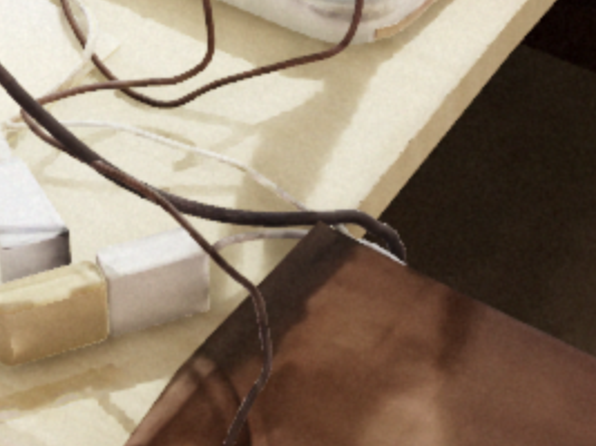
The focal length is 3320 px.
need distance the white charger block at <7, 201> to the small adapter at <39, 322>
Answer: roughly 0.06 m
need distance the point at <289, 328> to the point at <12, 63>
Answer: roughly 0.22 m
need distance the point at <217, 389> to the point at <193, 76>
Answer: roughly 0.19 m
